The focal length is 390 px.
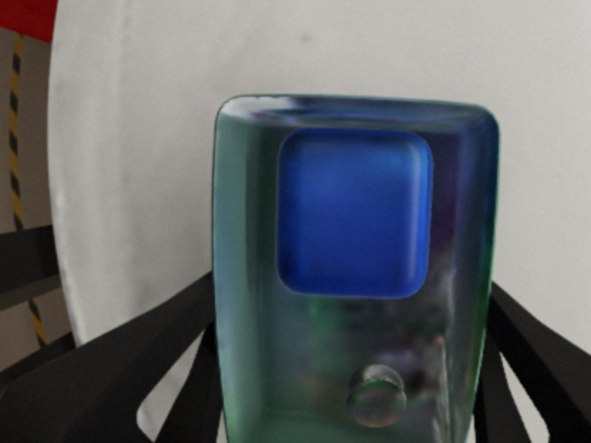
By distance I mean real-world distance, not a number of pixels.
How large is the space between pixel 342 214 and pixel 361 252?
0.42 inches

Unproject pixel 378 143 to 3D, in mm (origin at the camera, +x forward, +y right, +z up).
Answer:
(93, 20, 19)

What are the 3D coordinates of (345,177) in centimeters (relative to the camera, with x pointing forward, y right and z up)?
(9.4, 1.2, 1.1)

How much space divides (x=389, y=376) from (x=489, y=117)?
8.8 cm

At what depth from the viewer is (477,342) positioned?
0.287 ft

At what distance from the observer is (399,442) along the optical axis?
0.112 metres

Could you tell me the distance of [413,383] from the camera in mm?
122

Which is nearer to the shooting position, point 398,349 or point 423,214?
point 423,214

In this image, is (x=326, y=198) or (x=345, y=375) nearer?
(x=326, y=198)

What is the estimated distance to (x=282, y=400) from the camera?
0.131m

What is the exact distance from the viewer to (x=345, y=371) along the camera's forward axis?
0.412ft

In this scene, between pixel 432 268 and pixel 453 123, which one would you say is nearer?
pixel 453 123

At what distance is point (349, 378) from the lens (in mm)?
126

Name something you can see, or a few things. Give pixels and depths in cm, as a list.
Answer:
- small round cylinder [368,396]: 11.4 cm
- blue rounded block [370,227]: 9.5 cm

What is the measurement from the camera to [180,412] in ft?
0.312

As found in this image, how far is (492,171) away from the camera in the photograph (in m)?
0.083
